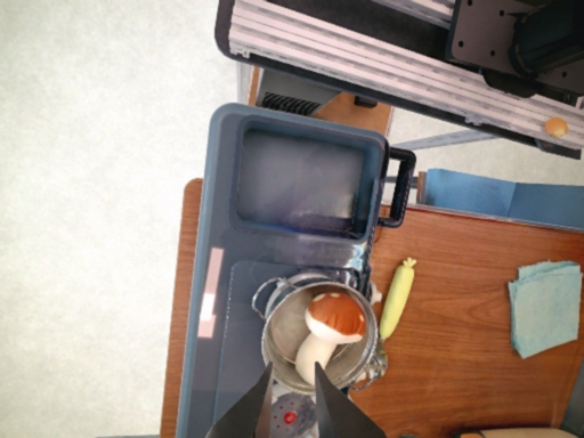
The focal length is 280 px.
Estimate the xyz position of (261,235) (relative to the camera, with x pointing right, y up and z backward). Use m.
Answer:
(-0.027, -0.015, -0.251)

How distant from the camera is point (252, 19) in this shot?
0.260 meters

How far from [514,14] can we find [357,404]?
48.1cm

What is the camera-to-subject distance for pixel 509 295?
372 mm

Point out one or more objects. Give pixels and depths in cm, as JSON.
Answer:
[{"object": "spoon", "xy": [394, 305], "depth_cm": 32.3}, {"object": "blue cloth", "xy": [540, 313], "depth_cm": 37.5}]

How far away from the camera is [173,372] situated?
30.2 cm

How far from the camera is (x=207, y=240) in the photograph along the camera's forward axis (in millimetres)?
243

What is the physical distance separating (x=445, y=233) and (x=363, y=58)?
0.221 m

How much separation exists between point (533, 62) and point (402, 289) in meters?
0.276

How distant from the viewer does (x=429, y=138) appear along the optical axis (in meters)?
0.642

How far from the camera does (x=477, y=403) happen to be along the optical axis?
39.1 cm

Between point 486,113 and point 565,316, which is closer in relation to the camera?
point 486,113

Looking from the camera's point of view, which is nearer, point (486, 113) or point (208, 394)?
point (208, 394)

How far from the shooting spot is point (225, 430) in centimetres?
12.2

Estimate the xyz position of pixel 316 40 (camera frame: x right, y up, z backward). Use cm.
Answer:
(2.4, 17.5, -27.3)

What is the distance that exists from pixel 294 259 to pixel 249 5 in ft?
0.796

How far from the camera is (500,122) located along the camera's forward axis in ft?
1.120

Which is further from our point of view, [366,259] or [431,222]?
[431,222]
